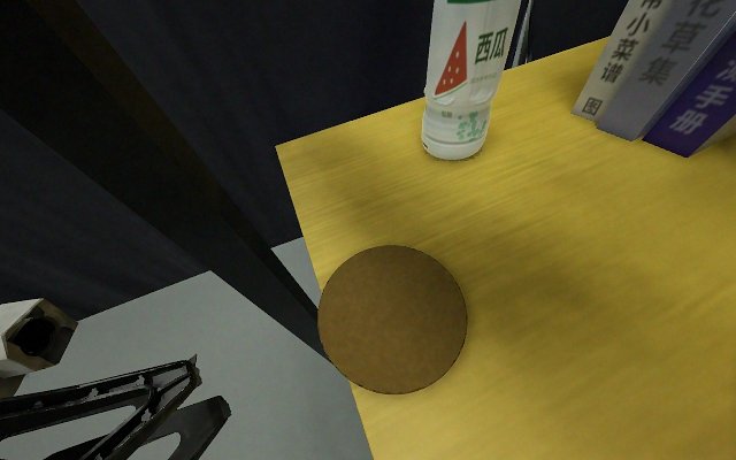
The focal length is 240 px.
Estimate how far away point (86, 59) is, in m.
0.134
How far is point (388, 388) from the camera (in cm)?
13.1
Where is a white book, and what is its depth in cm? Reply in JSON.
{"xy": [619, 51], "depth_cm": 22.4}
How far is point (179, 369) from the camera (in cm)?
10.4
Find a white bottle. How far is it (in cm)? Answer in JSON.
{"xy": [472, 83], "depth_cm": 19.0}
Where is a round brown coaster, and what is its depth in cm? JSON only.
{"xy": [405, 322], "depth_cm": 15.2}
